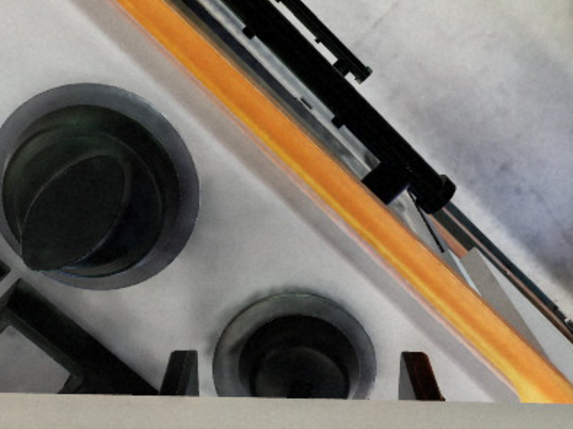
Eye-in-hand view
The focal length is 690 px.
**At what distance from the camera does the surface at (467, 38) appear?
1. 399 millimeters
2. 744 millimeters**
2

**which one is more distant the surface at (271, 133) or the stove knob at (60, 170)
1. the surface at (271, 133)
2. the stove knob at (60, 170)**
1

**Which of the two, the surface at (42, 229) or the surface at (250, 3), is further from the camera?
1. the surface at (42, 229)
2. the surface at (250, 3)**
2

